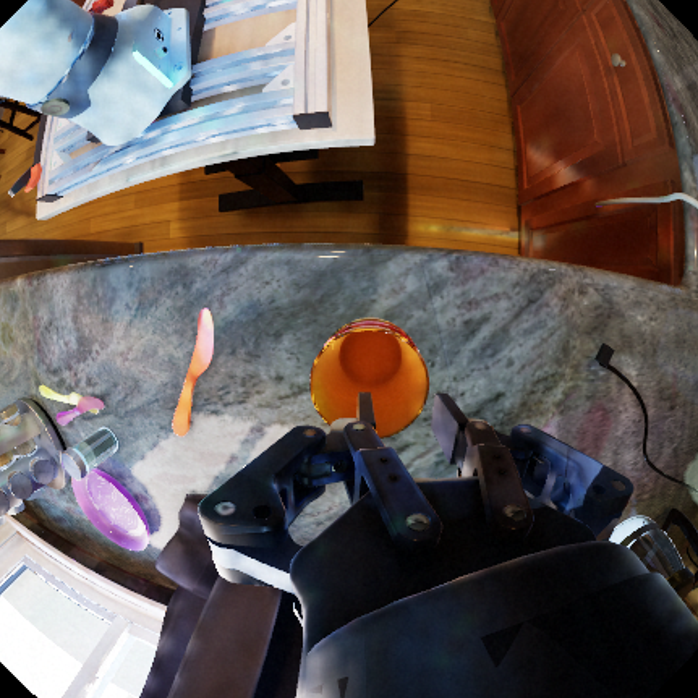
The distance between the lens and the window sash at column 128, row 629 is 35.7 centimetres.
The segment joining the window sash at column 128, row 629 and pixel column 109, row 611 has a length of 8.8 centimetres.
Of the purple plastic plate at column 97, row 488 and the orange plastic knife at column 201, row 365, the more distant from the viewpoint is the purple plastic plate.
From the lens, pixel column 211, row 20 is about 25.4 centimetres away.
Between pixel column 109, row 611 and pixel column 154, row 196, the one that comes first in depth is pixel column 109, row 611.
